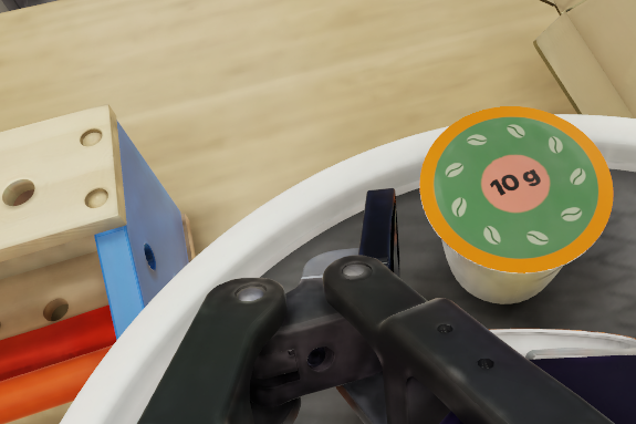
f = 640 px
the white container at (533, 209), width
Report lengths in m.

Approx. 0.05 m

